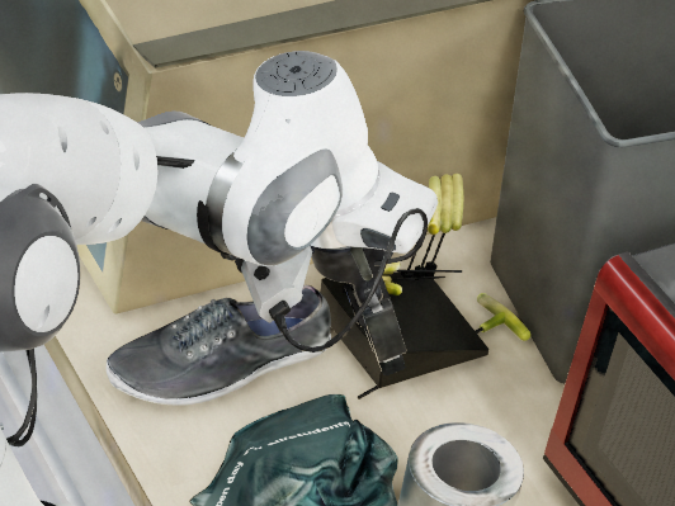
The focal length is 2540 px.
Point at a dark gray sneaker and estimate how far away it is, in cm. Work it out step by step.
Location: (208, 359)
Opposite edges: (194, 310), (229, 392)
Size in the image = sqrt((229 - 194)**2 + (392 - 310)**2) = 89 px
Real size ~ 8.8 cm
Distance = focal length * real size / size in the image = 2540 * 8.8 / 89 = 251.1 cm
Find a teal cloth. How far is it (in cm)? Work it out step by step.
Location: (272, 486)
Opposite edges: (190, 502), (394, 450)
Size in the image = sqrt((394 - 190)**2 + (502 - 450)**2) = 211 px
Real size ~ 20.3 cm
Distance = focal length * real size / size in the image = 2540 * 20.3 / 211 = 244.4 cm
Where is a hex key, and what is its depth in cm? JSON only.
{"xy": [448, 201], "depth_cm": 260.5}
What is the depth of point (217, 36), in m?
2.41
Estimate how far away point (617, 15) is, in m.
2.59
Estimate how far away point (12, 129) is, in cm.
181.4
